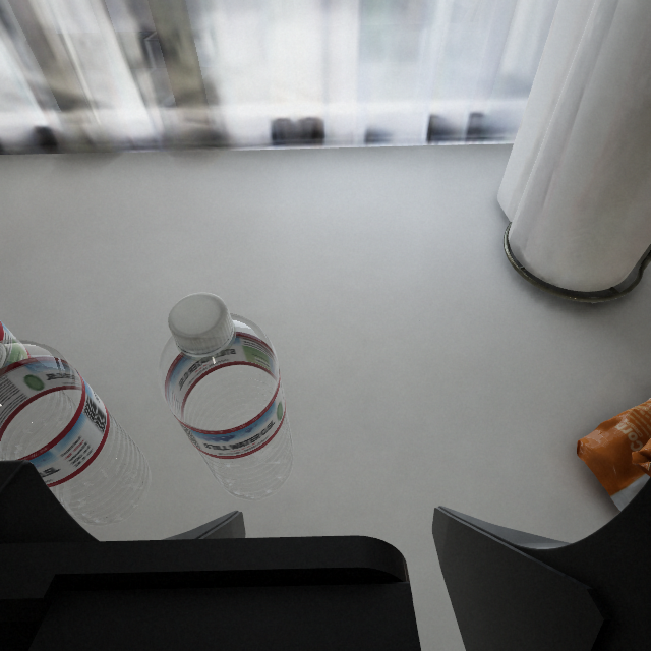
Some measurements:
Compute the depth of the water bottle located at column 236, row 444 in camera coordinates. [metres]
Answer: 0.265 m
Compute the depth of the wire paper towel holder located at column 529, row 279 in camera coordinates. [metres]
Answer: 0.471 m
Compute the depth of the spot at pixel column 602, row 118 in camera coordinates. [metres]
Answer: 0.347 m
